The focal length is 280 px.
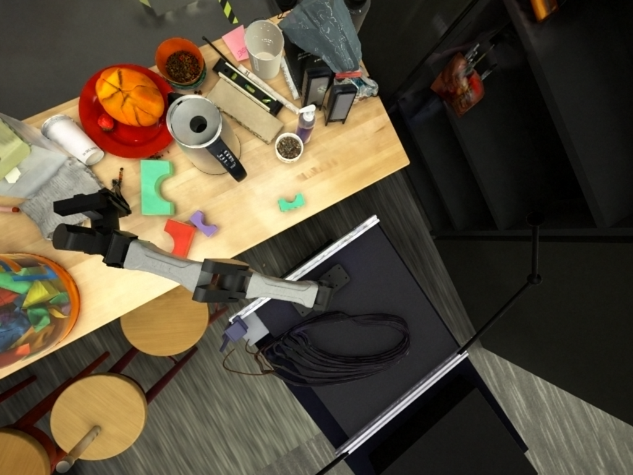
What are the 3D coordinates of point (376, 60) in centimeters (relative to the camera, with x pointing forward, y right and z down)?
(162.8, 35.4, -103.6)

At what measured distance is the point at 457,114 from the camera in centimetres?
131.6

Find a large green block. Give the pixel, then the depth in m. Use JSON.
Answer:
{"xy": [149, 197], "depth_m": 0.773}

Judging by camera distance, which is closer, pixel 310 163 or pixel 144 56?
pixel 310 163

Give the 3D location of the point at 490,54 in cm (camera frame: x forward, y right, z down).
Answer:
(134.4, 84.4, -88.9)

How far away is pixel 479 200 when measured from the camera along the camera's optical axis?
1707 millimetres

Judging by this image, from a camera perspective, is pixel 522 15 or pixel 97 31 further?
pixel 97 31

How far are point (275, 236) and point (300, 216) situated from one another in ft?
3.220

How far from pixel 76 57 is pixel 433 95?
2.134m

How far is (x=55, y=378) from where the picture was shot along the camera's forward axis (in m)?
1.632

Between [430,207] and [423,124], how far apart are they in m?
0.558

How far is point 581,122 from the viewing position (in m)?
0.920

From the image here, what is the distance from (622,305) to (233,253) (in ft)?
4.570

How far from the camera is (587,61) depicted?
922mm

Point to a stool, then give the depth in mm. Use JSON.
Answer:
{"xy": [110, 404], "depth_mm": 1090}

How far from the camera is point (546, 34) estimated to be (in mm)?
896

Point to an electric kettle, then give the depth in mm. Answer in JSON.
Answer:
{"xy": [195, 136], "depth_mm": 602}

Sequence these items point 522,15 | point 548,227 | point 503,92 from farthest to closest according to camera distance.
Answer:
1. point 503,92
2. point 548,227
3. point 522,15

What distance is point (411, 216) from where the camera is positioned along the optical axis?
78.01 inches

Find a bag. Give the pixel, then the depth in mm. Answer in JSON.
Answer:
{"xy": [318, 21], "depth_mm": 716}

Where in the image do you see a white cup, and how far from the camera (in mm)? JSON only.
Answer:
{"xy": [84, 149], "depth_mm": 727}

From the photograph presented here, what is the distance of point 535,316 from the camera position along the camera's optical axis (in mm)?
1435
